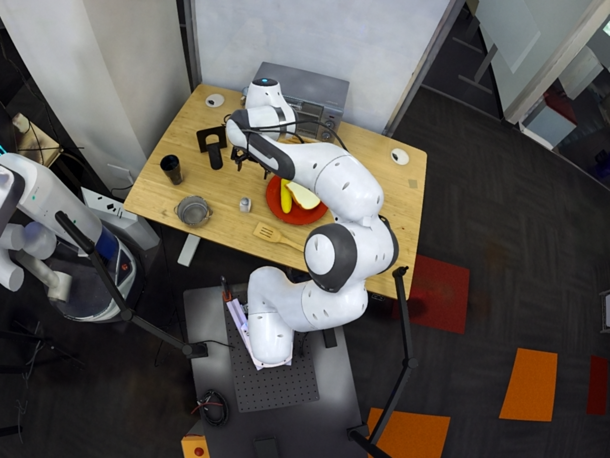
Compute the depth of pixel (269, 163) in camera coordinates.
Around 65 cm.
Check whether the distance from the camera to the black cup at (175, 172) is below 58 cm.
No.
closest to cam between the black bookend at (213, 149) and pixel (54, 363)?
It looks like the black bookend at (213, 149) is nearer.
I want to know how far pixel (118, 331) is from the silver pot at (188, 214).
Somewhere around 113 cm.
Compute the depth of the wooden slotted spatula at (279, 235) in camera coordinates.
I'd estimate 119 cm.
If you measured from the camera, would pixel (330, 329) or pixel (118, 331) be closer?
Pixel (330, 329).
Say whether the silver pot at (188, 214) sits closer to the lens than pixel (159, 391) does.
Yes.
